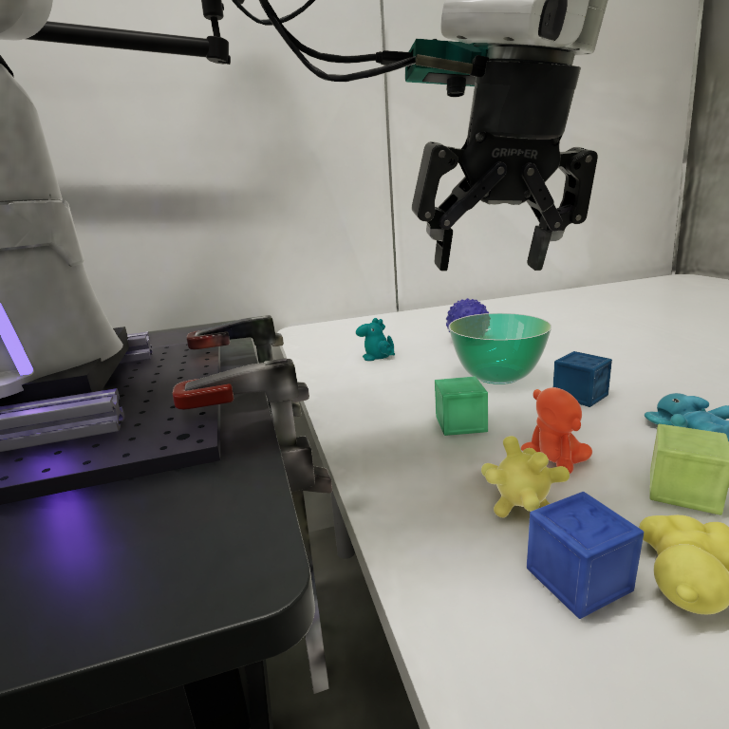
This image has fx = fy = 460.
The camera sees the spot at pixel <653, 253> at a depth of 135.2 centimetres.
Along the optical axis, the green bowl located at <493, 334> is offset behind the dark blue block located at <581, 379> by 17.0 centimetres.
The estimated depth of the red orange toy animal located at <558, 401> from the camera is 47.1 centimetres.
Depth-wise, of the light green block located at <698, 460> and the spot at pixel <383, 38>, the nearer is the light green block located at <698, 460>.
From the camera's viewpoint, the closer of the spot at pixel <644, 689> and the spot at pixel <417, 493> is the spot at pixel <644, 689>.
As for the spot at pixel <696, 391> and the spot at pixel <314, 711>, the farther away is the spot at pixel <314, 711>.
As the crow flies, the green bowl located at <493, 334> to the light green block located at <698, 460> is 41.3 centimetres.
